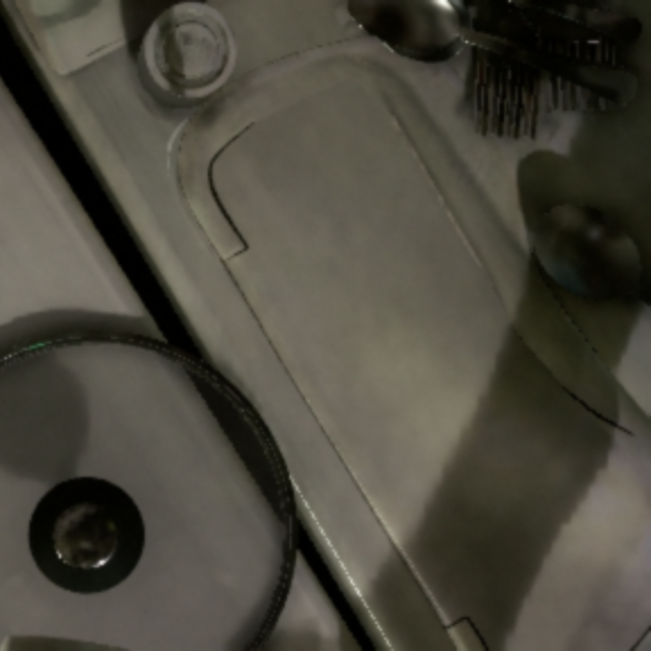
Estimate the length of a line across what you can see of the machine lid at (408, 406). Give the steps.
True size ≈ 10.3 cm
Edges: (336, 452), (522, 336)
Size in pixels = √((522 − 336)² + (452 − 336)²) = 219 px
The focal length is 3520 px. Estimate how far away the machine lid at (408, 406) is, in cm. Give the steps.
Distance = focal length × true size / size in pixels = 3520 × 10.3 / 219 = 165.6 cm
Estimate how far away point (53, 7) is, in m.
1.625
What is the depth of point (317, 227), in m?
1.662
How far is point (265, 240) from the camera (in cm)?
166.2
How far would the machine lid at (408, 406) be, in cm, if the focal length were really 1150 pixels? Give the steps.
Distance = focal length × true size / size in pixels = 1150 × 10.3 / 219 = 54.1 cm
